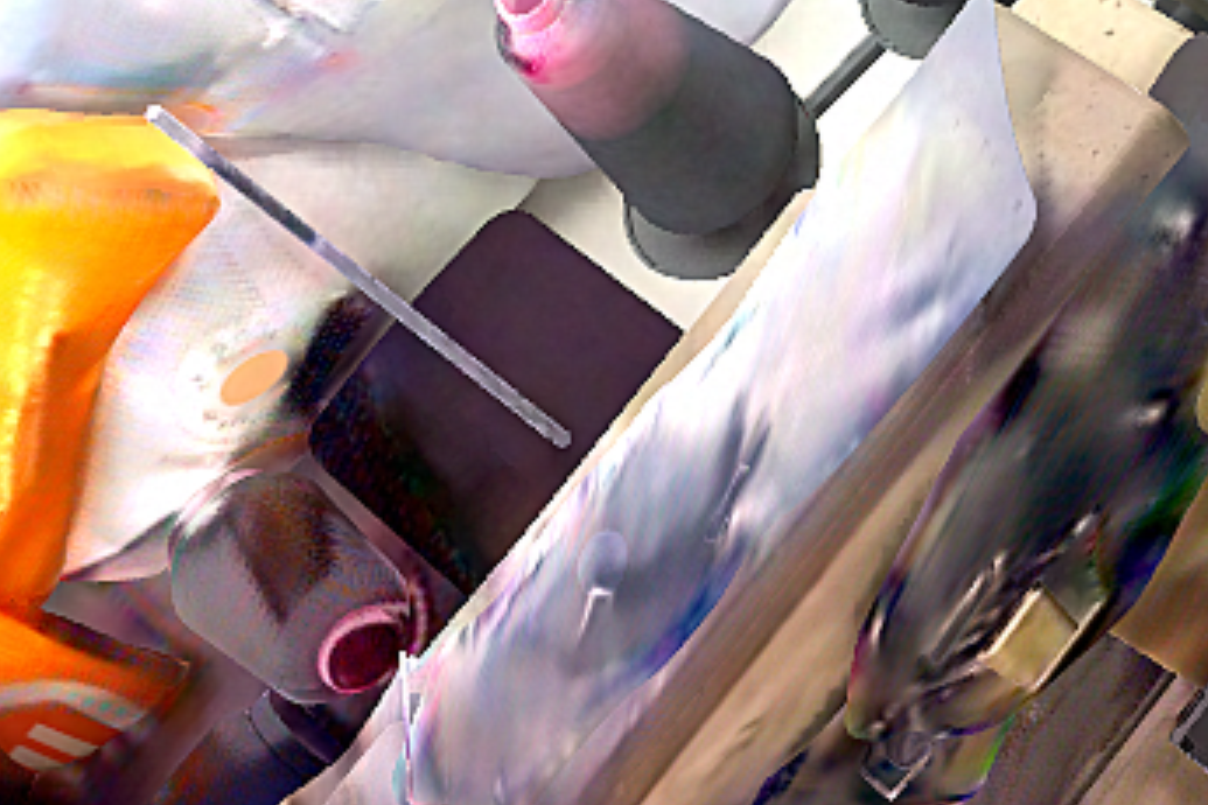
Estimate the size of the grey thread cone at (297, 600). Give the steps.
Real size ~ 11.5 cm
Opposite edges: (194, 497), (377, 680)
Size in the image = sqrt((377 - 194)**2 + (680 - 497)**2) = 259 px
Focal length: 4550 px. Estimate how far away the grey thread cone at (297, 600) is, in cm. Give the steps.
Distance = focal length * real size / size in the image = 4550 * 11.5 / 259 = 202.0 cm
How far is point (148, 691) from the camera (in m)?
2.003
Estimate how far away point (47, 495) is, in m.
1.922
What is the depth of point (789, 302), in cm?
145.1
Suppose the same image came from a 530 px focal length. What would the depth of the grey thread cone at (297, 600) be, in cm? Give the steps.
Distance = focal length * real size / size in the image = 530 * 11.5 / 259 = 23.5 cm
